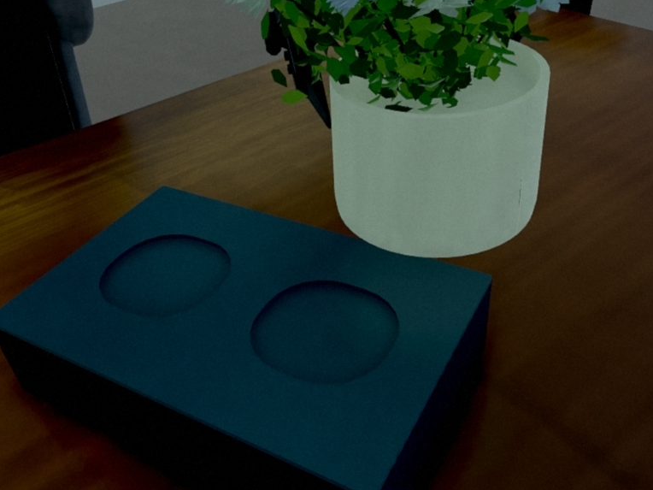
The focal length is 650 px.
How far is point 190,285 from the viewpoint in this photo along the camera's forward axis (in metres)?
0.369

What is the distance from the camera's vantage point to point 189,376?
310 millimetres

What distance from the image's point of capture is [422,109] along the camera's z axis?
29.3 centimetres

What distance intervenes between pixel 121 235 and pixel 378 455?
0.740ft

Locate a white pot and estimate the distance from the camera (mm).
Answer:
[432,82], 267 mm

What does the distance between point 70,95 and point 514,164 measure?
650 millimetres

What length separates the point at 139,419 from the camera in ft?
1.068

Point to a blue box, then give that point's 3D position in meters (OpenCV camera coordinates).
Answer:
[205, 302], at (-0.066, 0.031, 0.352)

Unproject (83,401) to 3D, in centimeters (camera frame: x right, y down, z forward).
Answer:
(-13.2, 8.5, 35.1)

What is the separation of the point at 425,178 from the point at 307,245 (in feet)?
0.379

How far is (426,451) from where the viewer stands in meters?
0.316

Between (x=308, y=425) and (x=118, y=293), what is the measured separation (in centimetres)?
14.8

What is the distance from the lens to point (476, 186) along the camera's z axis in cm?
29.2

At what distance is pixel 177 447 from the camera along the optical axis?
1.056ft

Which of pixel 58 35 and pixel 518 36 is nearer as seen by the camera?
pixel 518 36

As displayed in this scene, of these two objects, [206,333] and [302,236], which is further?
[302,236]

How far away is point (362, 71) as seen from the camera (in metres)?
0.274

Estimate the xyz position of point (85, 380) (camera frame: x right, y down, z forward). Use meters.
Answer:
(-0.124, 0.070, 0.333)

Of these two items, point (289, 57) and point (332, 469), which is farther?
point (289, 57)
